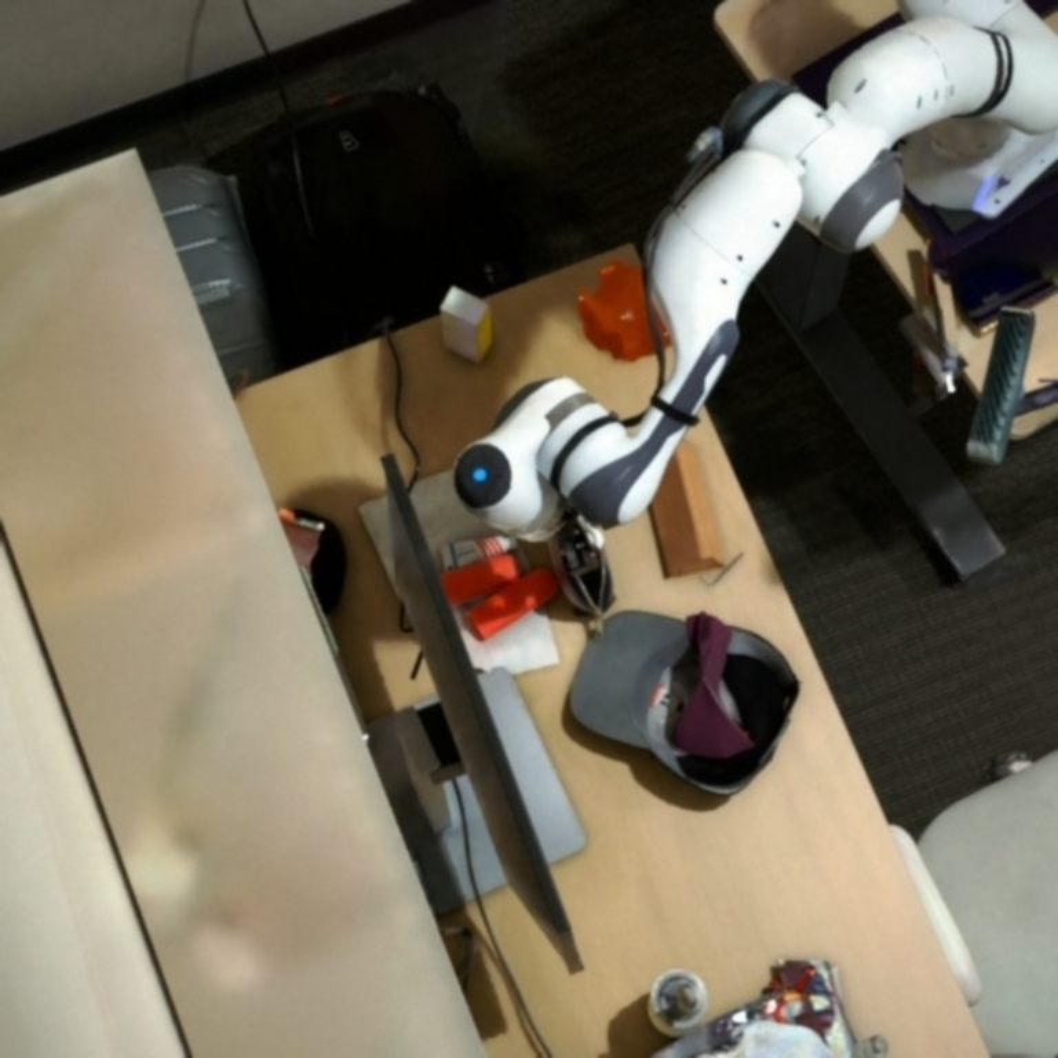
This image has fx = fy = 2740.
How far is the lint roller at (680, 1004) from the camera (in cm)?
307.1
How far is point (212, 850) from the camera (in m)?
2.51
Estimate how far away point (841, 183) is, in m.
2.90
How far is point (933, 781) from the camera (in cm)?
406.5
